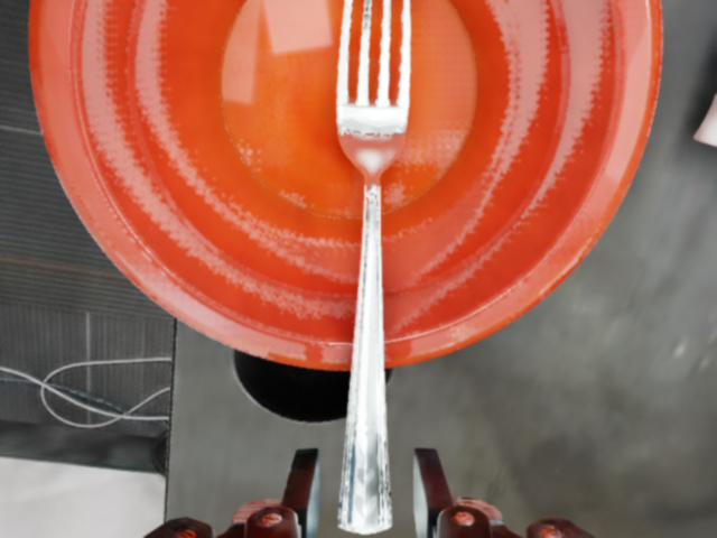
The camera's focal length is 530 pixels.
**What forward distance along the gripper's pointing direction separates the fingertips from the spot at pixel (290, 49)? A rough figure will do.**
0.04 meters

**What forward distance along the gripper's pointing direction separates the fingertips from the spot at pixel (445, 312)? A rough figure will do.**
0.02 meters

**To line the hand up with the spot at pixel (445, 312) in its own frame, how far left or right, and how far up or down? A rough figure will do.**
0.03 meters to the right, then 0.05 meters up

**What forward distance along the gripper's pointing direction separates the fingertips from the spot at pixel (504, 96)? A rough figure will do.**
0.03 meters

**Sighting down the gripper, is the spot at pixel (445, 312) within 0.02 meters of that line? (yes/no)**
no

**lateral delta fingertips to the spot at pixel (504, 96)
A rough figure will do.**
0.05 meters to the right

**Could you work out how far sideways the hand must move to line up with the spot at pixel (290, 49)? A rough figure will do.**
0.03 meters to the left

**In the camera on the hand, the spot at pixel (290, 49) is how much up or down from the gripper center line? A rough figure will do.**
0.14 meters up

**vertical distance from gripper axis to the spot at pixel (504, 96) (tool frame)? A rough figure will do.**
0.12 meters up

